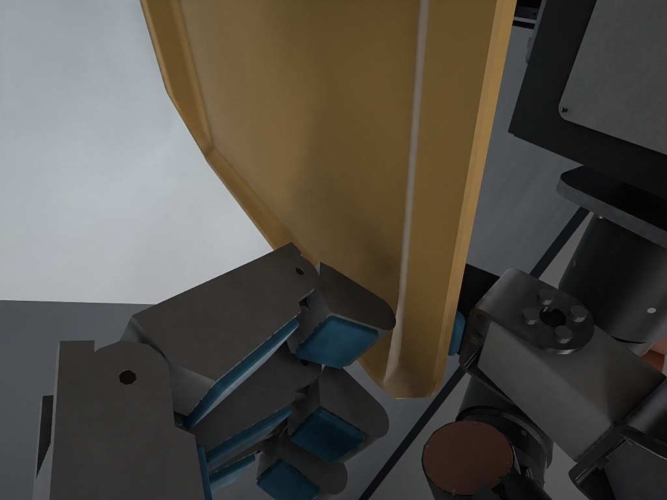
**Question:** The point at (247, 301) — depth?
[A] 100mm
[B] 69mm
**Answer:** [A]

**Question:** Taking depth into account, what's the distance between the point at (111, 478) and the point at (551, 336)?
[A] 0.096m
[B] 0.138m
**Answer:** [A]

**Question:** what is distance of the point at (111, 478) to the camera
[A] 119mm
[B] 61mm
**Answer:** [B]

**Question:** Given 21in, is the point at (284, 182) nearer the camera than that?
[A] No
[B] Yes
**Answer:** [B]

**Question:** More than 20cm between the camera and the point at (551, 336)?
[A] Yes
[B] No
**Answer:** [B]

